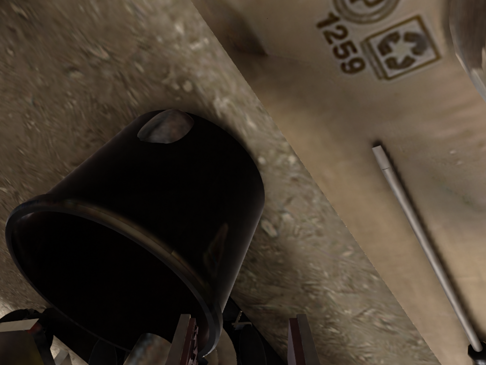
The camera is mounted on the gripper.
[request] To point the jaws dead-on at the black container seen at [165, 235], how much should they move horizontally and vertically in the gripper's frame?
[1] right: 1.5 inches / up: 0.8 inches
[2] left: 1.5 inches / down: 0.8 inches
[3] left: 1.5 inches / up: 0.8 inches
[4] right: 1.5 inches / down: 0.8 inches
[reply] 3
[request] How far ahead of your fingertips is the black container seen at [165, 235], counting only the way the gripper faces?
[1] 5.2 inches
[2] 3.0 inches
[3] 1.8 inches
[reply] 3
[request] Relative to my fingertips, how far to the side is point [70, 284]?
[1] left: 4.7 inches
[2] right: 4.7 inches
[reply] 1
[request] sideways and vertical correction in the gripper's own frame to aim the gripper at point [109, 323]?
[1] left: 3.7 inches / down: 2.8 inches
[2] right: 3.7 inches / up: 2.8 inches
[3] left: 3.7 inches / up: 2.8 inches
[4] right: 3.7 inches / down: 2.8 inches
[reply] 1
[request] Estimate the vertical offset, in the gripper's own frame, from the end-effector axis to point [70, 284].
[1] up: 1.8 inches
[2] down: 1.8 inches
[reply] 2
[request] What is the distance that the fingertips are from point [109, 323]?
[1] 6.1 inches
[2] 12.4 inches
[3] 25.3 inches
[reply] 1
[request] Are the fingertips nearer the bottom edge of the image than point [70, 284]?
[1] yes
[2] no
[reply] 1
